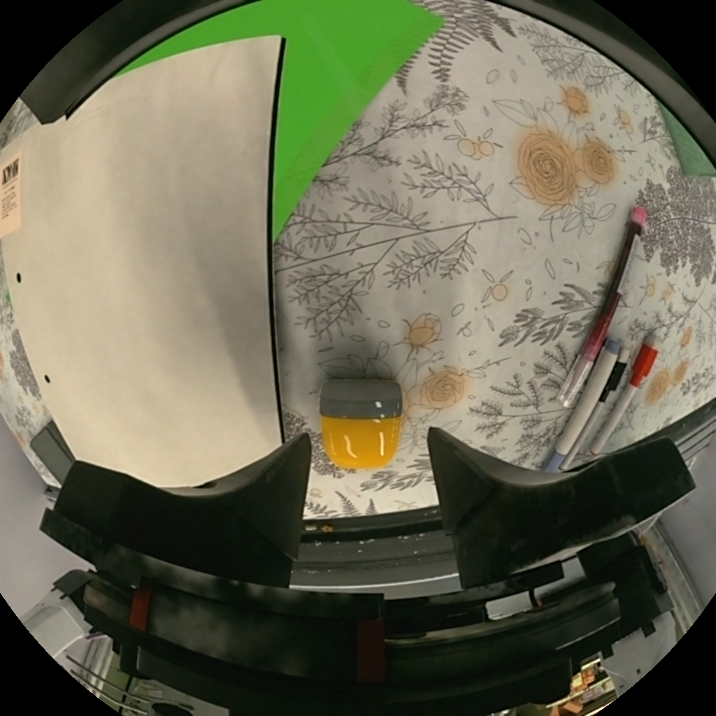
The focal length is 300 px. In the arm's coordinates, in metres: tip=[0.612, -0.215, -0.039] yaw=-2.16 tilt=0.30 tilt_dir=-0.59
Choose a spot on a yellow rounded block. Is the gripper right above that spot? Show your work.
Yellow rounded block: pixel (343, 434)
Spot straight below the gripper: (367, 413)
Error right in the image ≈ -0.013 m
Error up in the image ≈ -0.013 m
Image right, in the arm's axes = (cos(yaw), sin(yaw)) = (cos(-2.16), sin(-2.16)) = (-0.556, -0.831)
Image up, in the arm's axes = (-sin(yaw), cos(yaw)) = (0.831, -0.556)
Move = error right × image right + error up × image up = -0.013 × (-0.556, -0.831) + (-0.013) × (0.831, -0.556) = (-0.004, 0.018) m
Target = tip + move = (0.612, -0.215) + (-0.004, 0.018) = (0.608, -0.197) m
Length of the move = √((-0.004)² + 0.018²) = 0.018 m
Lined up (within 0.02 m)? 0.018 < 0.02, so yes
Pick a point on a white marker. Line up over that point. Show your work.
White marker: pixel (605, 431)
Spot straight below the gripper: (367, 413)
Error right in the image ≈ 0.196 m
Error up in the image ≈ -0.056 m
Image right, in the arm's axes = (cos(yaw), sin(yaw)) = (cos(-2.16), sin(-2.16)) = (-0.556, -0.831)
Image up, in the arm's axes = (-sin(yaw), cos(yaw)) = (0.831, -0.556)
Move = error right × image right + error up × image up = 0.196 × (-0.556, -0.831) + (-0.056) × (0.831, -0.556) = (-0.156, -0.132) m
Target = tip + move = (0.612, -0.215) + (-0.156, -0.132) = (0.456, -0.347) m
Length of the move = √((-0.156)² + (-0.132)²) = 0.204 m
Lined up already (within 0.02 m)? 0.204 ≥ 0.02, so no
